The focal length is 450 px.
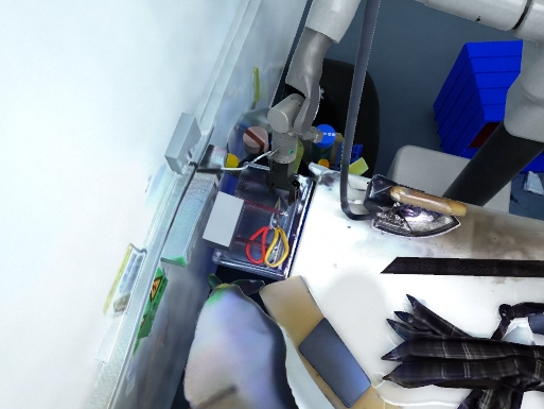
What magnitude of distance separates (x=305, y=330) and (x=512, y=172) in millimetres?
734

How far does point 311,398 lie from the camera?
96.9 centimetres

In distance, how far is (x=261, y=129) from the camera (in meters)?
1.470

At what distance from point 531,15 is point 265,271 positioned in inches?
30.59

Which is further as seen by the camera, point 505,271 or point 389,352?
point 505,271

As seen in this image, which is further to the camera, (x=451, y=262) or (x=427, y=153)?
(x=427, y=153)

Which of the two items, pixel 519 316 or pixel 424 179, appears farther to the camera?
pixel 424 179

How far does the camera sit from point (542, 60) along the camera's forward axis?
2.767 feet

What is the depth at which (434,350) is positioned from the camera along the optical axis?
100.3cm

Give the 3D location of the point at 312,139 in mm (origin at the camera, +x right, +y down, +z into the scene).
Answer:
(99, -157, 1089)

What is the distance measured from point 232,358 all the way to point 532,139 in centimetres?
86.3

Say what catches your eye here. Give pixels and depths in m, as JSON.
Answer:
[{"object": "dark fabric strip", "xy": [430, 269], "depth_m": 1.111}, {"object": "clothes iron", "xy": [403, 215], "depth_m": 1.133}]

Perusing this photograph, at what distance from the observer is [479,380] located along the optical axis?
3.193 feet

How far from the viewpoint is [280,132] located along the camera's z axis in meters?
0.946

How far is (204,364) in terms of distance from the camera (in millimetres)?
881

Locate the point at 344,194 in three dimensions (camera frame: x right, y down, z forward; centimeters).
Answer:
(16.4, -2.1, 100.7)

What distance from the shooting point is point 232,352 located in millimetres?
889

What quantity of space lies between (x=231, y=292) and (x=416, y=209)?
515 millimetres
